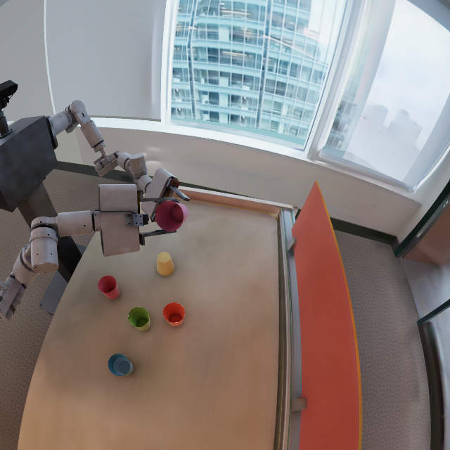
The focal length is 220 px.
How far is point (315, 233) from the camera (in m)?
0.765
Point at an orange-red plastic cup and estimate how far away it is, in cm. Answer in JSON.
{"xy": [177, 313], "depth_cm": 76.9}
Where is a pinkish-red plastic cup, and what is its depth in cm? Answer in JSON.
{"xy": [112, 287], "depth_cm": 79.3}
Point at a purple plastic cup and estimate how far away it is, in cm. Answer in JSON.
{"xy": [165, 217], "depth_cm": 57.9}
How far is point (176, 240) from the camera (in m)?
1.012
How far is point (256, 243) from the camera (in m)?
1.065
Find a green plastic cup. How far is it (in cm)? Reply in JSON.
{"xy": [142, 320], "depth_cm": 72.9}
